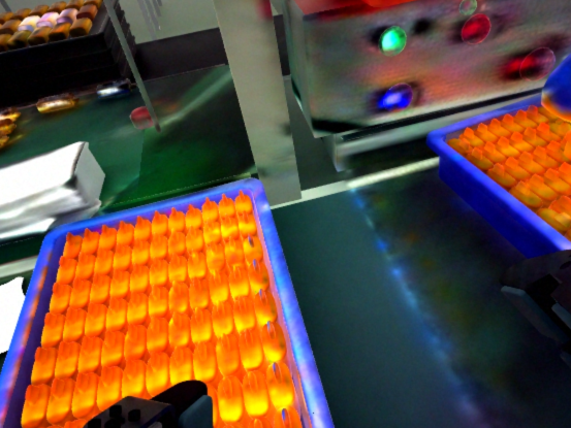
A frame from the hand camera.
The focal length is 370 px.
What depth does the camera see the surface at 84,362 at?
Approximately 38.9 cm.
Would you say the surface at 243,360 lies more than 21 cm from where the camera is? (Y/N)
Y
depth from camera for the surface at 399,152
The camera is 65.7 cm from the surface at 399,152.
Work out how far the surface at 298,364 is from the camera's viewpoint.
Looks like 35.3 cm.
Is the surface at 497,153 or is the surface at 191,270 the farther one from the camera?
The surface at 497,153, it's more distant.
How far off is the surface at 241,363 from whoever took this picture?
Estimated at 37.4 cm.
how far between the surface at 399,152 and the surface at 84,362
56.1 cm or so.
